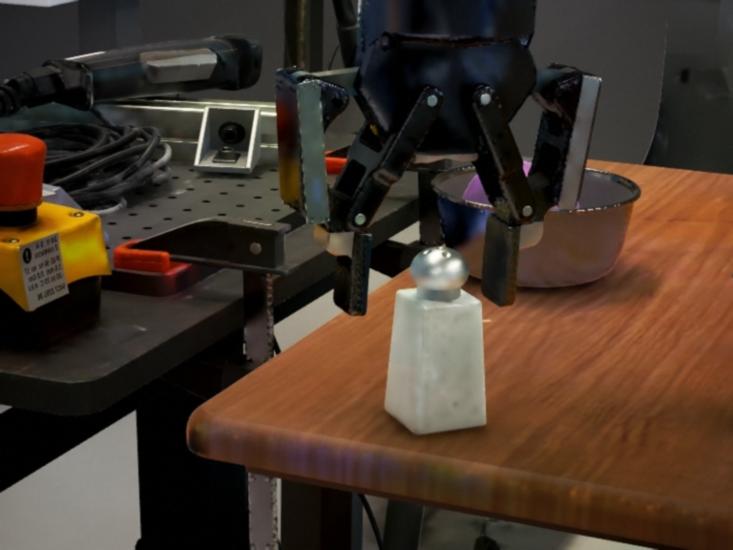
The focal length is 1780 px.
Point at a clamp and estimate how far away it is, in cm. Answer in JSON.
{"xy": [220, 239], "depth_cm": 99.6}
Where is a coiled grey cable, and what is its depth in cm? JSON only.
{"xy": [155, 179], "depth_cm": 118.1}
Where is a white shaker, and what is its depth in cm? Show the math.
Location: (425, 367)
Edge pixels: (429, 248), (436, 432)
Span in pixels = √((436 - 429)² + (432 - 248)²) = 184 px
Physical span ≈ 8.0 cm
Depth = focal length · physical span / span in pixels = 1780 · 8.0 / 184 = 77.4 cm
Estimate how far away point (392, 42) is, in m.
0.725
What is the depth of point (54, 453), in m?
1.012
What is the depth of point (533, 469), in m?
0.740
